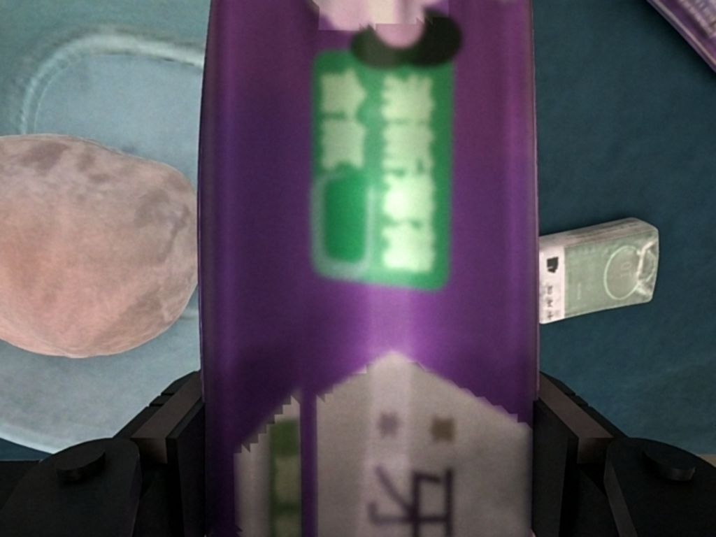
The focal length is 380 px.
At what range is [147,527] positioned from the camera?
4.9 cm

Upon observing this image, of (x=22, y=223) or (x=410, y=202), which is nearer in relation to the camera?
(x=410, y=202)

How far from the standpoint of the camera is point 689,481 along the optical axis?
0.04 metres

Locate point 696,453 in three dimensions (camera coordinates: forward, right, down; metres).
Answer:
(0.340, 0.306, 0.167)

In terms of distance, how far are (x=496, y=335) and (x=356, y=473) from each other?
0.03 metres

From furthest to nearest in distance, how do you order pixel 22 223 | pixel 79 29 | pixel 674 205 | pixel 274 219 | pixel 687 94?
pixel 674 205 → pixel 687 94 → pixel 79 29 → pixel 22 223 → pixel 274 219

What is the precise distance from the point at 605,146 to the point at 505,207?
0.22 m

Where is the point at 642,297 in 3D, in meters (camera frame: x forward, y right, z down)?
(0.243, 0.184, 0.019)

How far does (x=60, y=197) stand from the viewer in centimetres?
14.9

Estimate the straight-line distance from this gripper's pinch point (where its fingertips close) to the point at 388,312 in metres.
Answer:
0.03

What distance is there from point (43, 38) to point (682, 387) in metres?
0.49

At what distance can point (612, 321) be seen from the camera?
0.28 m

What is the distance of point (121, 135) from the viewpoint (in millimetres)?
211

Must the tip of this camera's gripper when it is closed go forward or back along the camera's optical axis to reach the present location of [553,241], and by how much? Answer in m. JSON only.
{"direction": "forward", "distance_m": 0.146}

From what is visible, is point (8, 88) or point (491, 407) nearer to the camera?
point (491, 407)

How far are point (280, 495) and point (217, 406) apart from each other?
0.02 meters

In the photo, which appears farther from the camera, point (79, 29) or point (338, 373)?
point (79, 29)

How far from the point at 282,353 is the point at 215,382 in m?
0.01

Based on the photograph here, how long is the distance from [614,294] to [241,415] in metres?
0.26

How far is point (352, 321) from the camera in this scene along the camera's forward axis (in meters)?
0.06

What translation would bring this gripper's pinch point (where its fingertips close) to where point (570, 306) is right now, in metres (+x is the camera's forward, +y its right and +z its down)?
(0.155, 0.136, -0.005)

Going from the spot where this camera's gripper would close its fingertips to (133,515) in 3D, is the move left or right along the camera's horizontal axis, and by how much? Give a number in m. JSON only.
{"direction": "left", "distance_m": 0.027}

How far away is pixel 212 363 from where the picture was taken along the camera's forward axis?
63 mm

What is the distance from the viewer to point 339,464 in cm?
6.3

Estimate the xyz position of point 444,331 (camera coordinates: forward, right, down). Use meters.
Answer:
(0.063, 0.015, 0.011)

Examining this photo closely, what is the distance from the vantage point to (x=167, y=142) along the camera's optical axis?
0.21 m

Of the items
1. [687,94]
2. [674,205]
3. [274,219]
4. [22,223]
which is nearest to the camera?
[274,219]
